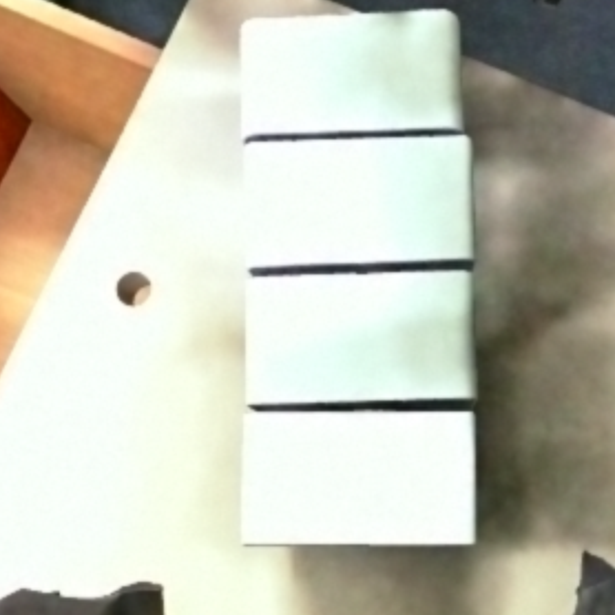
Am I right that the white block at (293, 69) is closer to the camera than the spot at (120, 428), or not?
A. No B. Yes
B
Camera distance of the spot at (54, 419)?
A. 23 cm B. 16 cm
B
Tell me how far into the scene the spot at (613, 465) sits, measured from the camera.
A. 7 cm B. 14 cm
B
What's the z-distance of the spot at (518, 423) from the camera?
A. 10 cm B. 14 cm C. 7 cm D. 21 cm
B
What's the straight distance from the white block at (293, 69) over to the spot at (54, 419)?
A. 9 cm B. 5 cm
A
